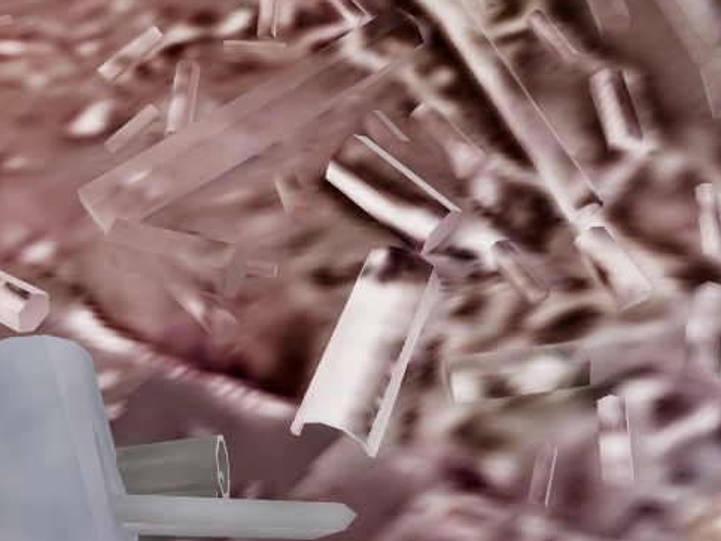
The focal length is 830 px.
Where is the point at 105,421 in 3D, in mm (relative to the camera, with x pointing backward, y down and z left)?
(-209, 38, 65)

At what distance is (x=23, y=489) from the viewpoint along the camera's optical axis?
0.595 ft

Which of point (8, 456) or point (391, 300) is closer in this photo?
point (8, 456)

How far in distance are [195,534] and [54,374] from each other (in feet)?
0.170

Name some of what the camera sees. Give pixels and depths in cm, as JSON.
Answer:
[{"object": "scrap pipe", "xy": [353, 358], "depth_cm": 22.1}]

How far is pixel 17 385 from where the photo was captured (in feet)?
0.643

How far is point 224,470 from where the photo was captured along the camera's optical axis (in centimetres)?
21.6

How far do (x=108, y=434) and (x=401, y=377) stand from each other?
0.257 feet

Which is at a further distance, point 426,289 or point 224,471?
point 426,289

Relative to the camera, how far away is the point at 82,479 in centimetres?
18.8

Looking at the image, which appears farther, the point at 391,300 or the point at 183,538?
the point at 391,300

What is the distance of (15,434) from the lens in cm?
18.9

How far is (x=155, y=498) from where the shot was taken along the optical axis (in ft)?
0.638

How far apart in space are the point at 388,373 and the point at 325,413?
0.071 feet

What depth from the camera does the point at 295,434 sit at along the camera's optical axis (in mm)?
222

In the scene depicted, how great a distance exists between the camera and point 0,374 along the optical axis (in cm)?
19.7

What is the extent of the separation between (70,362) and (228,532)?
0.058 meters

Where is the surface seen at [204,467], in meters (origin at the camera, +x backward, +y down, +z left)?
(-0.202, 0.048, 0.038)
